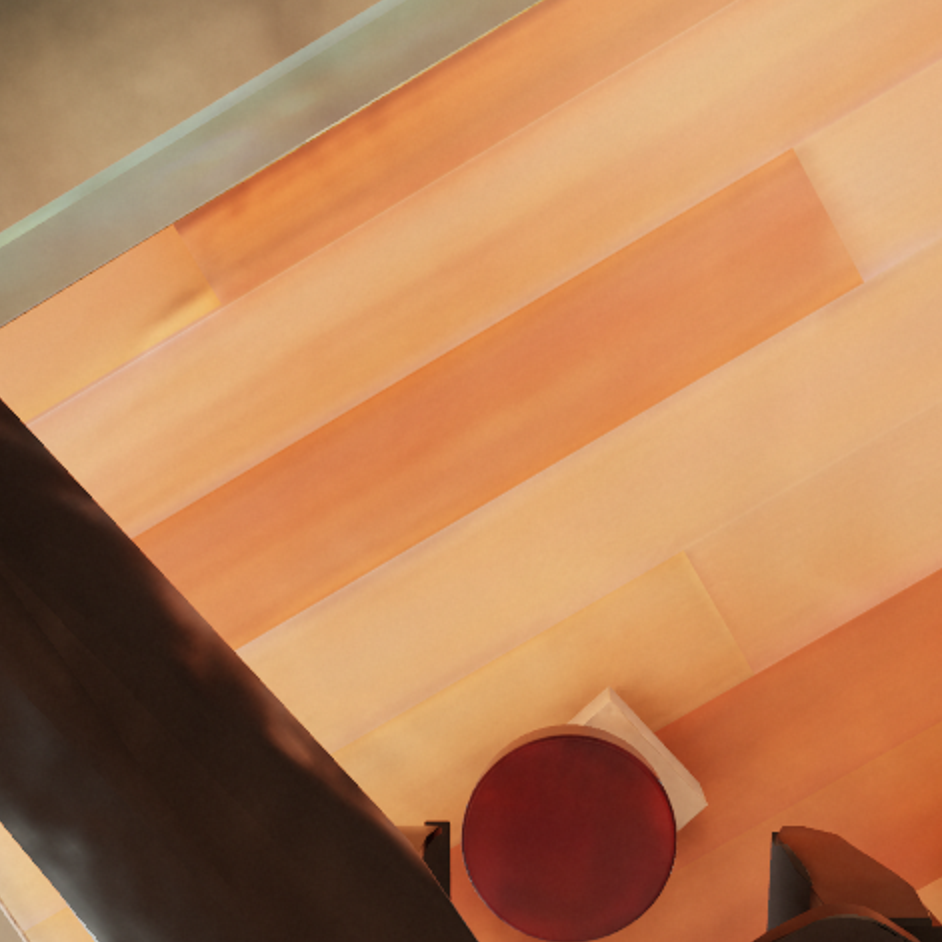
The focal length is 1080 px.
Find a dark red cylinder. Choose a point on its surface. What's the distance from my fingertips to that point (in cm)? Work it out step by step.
Where the fingertips would meet: at (610, 889), depth ≈ 18.7 cm
Dark red cylinder: at (577, 855), depth ≈ 20.0 cm
Forward = object depth - fingertip depth = 20.0 - 18.7 = 1.3 cm
Right of the fingertips ≈ -0.6 cm
Down from the fingertips ≈ -0.3 cm
Distance = sqrt(forward^2 + right^2 + down^2) = sqrt(1.3^2 + (-0.6)^2 + (-0.3)^2) = 1.5 cm
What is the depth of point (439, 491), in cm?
22.3
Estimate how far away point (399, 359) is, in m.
0.22
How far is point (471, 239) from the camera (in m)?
0.22
